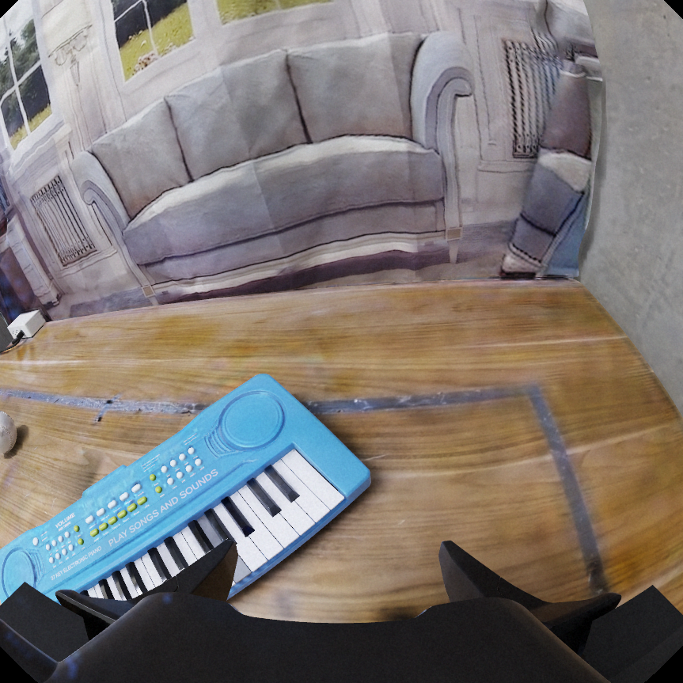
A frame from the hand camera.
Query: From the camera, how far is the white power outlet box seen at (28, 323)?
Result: It's roughly 573 mm from the lens.
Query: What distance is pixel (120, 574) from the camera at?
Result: Approximately 178 mm.
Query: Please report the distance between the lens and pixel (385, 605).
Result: That's 190 mm.
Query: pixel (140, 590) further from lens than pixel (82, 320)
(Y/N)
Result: N
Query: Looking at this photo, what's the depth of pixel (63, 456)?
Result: 312 mm from the camera.
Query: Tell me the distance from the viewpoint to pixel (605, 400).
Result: Around 296 mm.
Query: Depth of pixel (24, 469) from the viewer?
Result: About 286 mm from the camera.
